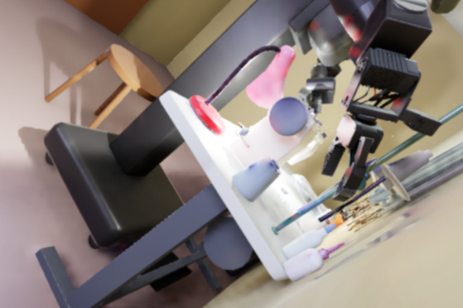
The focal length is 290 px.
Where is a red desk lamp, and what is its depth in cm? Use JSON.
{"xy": [263, 90], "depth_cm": 82.3}
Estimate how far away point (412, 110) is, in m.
0.52
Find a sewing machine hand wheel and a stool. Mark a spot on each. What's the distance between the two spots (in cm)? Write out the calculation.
Sewing machine hand wheel: pixel (286, 122), depth ≈ 75.0 cm
Stool: pixel (145, 79), depth ≈ 150.4 cm
Offset in the image plane ≈ 72.5 cm
Depth offset = 150.4 − 75.0 = 75.4 cm
Distance = √(offset in the image plane² + depth offset²) = √(72.5² + 75.4²) = 104.6 cm
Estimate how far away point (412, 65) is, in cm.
47.8
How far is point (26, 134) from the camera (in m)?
1.29
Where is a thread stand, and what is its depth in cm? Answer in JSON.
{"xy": [387, 182], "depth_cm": 65.2}
